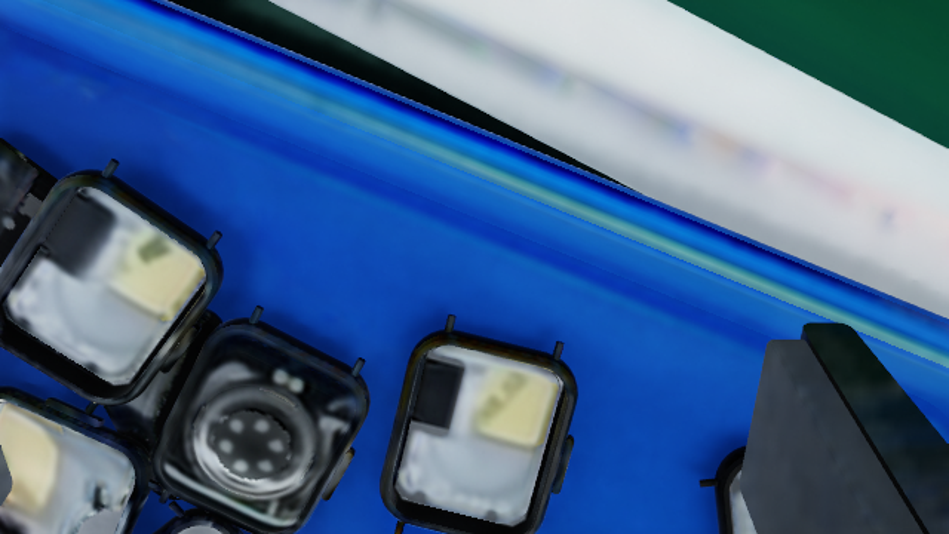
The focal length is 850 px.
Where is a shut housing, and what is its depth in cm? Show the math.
Pixel: (278, 417)
Edges: (181, 390), (345, 470)
Apparent size = √((345 - 181)² + (470 - 390)²) = 182 px
Physical size ≈ 3.7 cm
Depth = focal length · physical size / apparent size = 850 · 3.7 / 182 = 17.3 cm
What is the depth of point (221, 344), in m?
0.167
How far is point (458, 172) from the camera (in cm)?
15.2
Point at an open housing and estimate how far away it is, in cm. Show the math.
Pixel: (122, 294)
Edges: (23, 232), (188, 347)
Apparent size = √((188 - 23)² + (347 - 232)²) = 201 px
Physical size ≈ 3.7 cm
Depth = focal length · physical size / apparent size = 850 · 3.7 / 201 = 15.6 cm
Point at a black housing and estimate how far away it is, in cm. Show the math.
Pixel: (512, 442)
Edges: (394, 416), (569, 458)
Apparent size = √((569 - 394)² + (458 - 416)²) = 180 px
Physical size ≈ 3.7 cm
Depth = focal length · physical size / apparent size = 850 · 3.7 / 180 = 17.5 cm
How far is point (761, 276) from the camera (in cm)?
15.1
